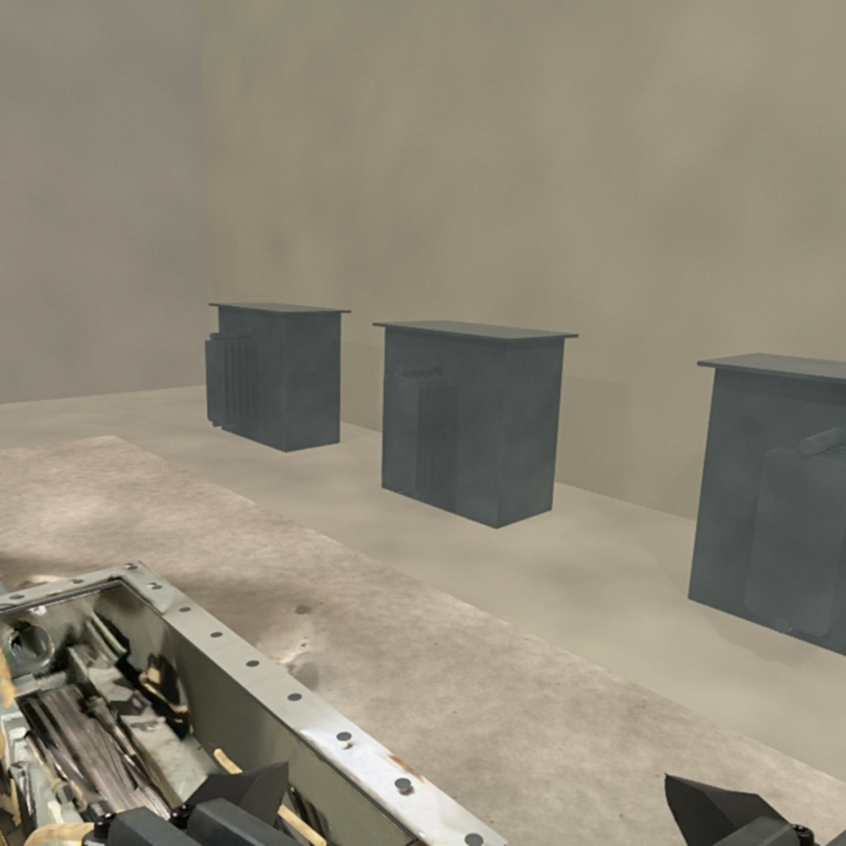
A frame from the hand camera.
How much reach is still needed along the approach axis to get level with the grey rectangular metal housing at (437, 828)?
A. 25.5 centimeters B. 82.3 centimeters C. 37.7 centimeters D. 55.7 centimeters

C

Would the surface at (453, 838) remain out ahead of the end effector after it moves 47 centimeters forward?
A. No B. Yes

A

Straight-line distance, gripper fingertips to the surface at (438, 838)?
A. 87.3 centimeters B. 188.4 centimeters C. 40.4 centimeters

C

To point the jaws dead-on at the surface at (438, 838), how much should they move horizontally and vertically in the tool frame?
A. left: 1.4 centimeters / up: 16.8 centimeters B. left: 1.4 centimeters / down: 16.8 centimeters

B

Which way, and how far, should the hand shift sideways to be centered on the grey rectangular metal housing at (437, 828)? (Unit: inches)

Left: 0.6 inches

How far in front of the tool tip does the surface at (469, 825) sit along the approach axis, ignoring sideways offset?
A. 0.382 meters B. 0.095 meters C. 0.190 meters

A

